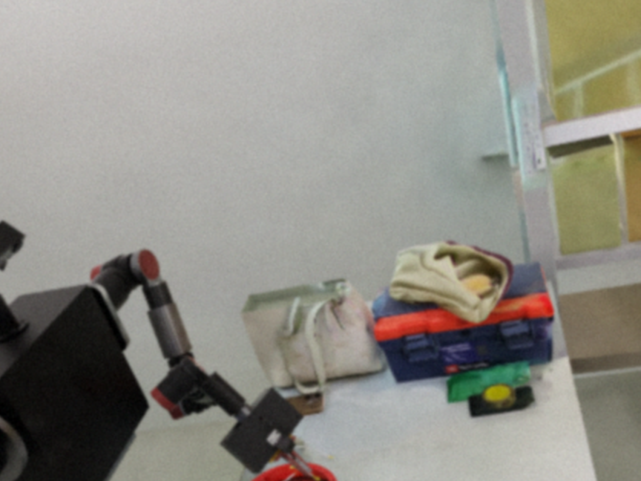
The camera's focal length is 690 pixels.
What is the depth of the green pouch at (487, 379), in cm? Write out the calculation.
Real span ~ 18.8 cm
Opposite edges: (447, 390), (528, 369)
Span in pixels = sqrt((528 - 447)**2 + (390 - 369)**2) = 84 px
Depth = focal length * real span / span in pixels = 690 * 18.8 / 84 = 154.4 cm
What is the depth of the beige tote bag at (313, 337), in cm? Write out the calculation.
Real span ~ 25.3 cm
Opposite edges: (297, 286), (327, 381)
Span in pixels = sqrt((327 - 297)**2 + (381 - 286)**2) = 100 px
Depth = focal length * real span / span in pixels = 690 * 25.3 / 100 = 174.6 cm
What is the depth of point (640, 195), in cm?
177.7
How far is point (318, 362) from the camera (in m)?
1.66
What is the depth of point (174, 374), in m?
1.27
